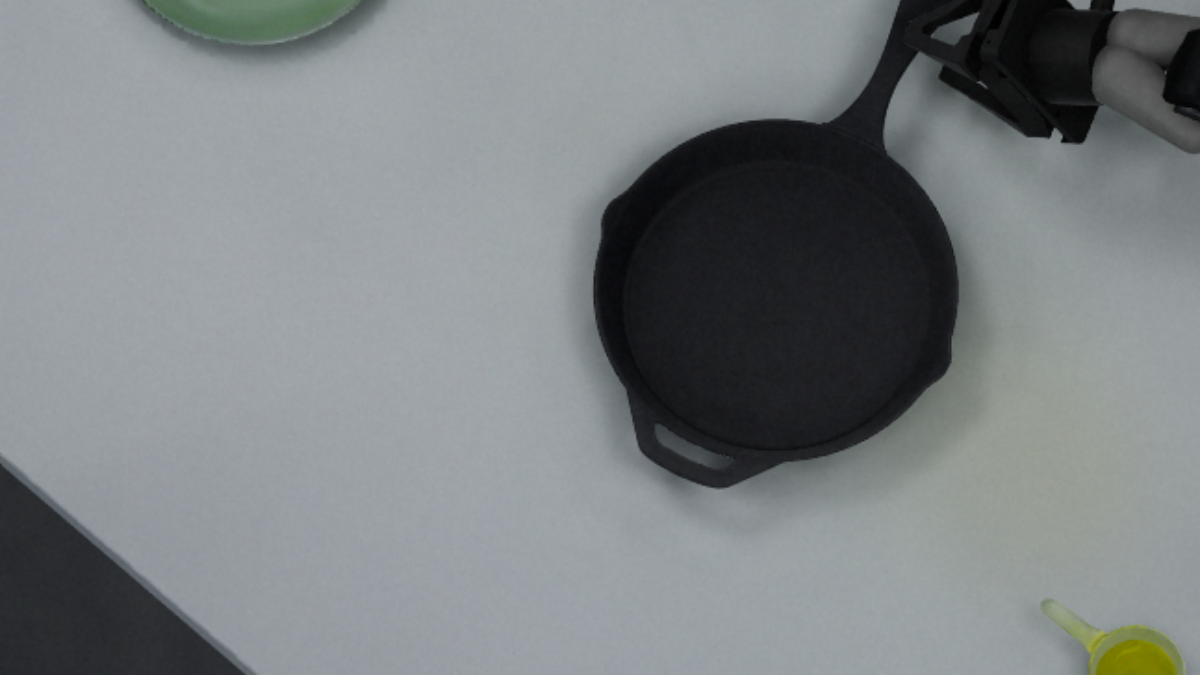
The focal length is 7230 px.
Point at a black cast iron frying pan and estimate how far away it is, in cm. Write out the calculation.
Position in the image: (826, 260)
Opposite edges: (738, 122), (937, 381)
Span in pixels = √((937 − 738)² + (381 − 122)²) = 327 px
True span ≈ 20.2 cm
Depth = focal length × true span / span in pixels = 7230 × 20.2 / 327 = 446.6 cm
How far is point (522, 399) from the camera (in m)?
4.319
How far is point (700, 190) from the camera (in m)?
4.365
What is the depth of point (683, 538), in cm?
429.0
